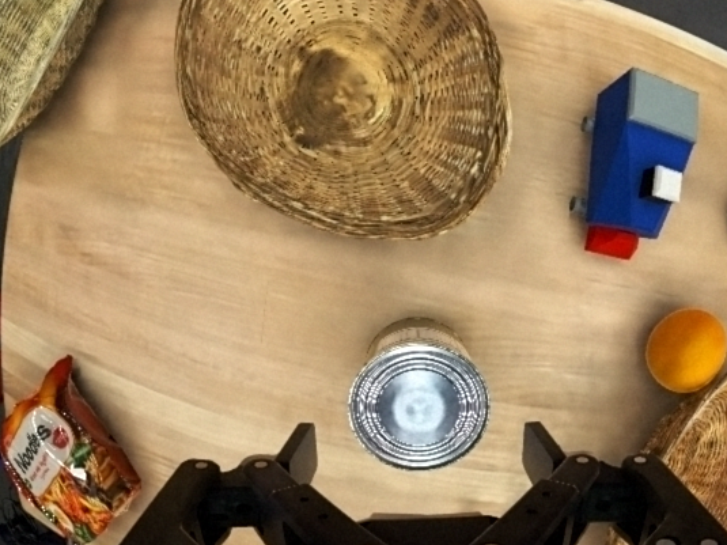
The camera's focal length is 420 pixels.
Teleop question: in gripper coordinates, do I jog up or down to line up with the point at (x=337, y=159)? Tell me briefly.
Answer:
It's up in the gripper's frame.
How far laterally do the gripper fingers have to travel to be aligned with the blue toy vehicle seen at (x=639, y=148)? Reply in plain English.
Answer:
Roughly 12.1 cm to the right for the blue toy vehicle seen at (x=639, y=148).
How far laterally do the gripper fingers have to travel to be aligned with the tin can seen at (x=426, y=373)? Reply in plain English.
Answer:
Roughly 0.3 cm to the right for the tin can seen at (x=426, y=373).
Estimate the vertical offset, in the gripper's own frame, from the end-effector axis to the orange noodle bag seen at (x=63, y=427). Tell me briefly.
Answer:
It's 6.2 cm down.
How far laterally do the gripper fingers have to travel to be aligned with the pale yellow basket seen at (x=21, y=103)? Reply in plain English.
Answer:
Roughly 29.5 cm to the left for the pale yellow basket seen at (x=21, y=103).
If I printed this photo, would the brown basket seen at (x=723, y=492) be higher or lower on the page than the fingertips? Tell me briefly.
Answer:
In the photo, the brown basket seen at (x=723, y=492) appears lower than the fingertips.
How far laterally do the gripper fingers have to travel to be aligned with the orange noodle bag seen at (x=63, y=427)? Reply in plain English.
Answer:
Roughly 27.6 cm to the left for the orange noodle bag seen at (x=63, y=427).
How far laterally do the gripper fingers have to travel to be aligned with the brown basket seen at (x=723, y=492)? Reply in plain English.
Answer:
Roughly 26.1 cm to the right for the brown basket seen at (x=723, y=492).
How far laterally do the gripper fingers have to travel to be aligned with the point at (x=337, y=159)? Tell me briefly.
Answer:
Roughly 5.0 cm to the left for the point at (x=337, y=159).
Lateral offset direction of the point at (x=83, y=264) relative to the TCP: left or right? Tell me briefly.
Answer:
Left, judging by the image.
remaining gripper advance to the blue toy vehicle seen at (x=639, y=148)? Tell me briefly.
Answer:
The blue toy vehicle seen at (x=639, y=148) is 3.2 cm ahead.
